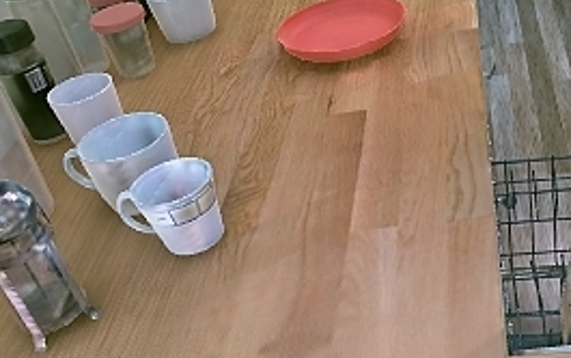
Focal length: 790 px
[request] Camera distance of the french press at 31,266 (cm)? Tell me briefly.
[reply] Estimated at 75 centimeters.
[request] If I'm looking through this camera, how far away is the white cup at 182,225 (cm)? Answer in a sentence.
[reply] Its depth is about 82 centimeters.
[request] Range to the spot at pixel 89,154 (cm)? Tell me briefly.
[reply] Looks like 95 centimeters.
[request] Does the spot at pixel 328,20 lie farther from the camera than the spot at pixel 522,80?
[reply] no
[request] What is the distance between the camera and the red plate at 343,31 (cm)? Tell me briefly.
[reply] Depth: 122 centimeters.
